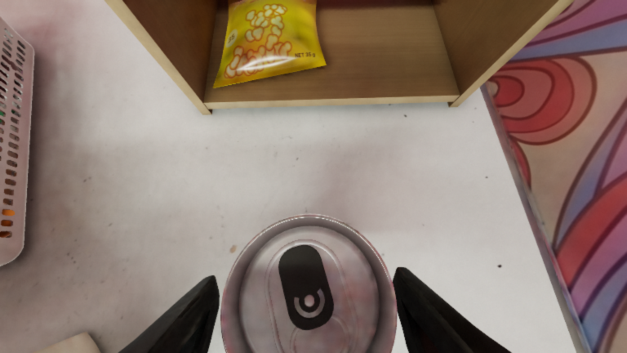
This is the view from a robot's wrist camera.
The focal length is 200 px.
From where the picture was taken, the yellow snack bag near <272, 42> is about 22.2cm away.
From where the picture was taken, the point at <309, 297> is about 6.4cm away.
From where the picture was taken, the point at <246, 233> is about 20.9cm away.
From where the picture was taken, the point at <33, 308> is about 18.7cm away.
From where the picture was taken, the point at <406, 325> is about 8.1cm away.
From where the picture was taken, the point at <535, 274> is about 20.0cm away.
